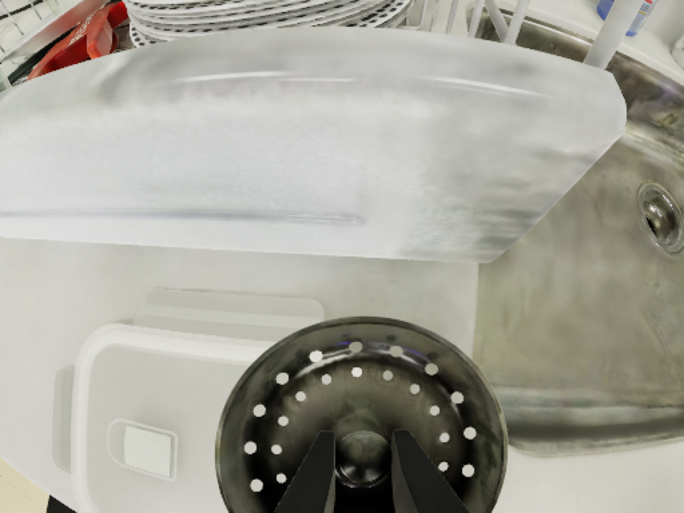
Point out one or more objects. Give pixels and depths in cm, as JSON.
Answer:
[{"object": "white wire dish rack", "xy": [374, 140], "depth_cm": 7.5}]

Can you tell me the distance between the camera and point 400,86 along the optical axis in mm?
60

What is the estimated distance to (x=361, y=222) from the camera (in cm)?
11.5

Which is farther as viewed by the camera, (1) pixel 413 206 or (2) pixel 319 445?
(1) pixel 413 206

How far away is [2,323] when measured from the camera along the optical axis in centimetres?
17.7

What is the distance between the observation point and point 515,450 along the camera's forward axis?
6.07 inches

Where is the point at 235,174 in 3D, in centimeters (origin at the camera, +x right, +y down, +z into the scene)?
(-2.9, -2.3, 9.3)

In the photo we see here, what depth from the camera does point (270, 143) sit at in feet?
0.257

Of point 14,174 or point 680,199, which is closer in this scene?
point 14,174

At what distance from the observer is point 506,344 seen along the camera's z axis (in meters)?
0.312

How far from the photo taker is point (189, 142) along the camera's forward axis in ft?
0.255

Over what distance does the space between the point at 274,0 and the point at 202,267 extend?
0.543ft

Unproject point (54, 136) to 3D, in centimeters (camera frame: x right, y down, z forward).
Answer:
(-7.9, -3.3, 7.1)

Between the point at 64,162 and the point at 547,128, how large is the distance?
0.131 meters

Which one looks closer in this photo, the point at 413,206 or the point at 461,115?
the point at 461,115

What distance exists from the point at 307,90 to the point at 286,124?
12 millimetres

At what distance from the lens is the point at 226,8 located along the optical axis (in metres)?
0.172

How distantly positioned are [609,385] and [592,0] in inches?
19.53
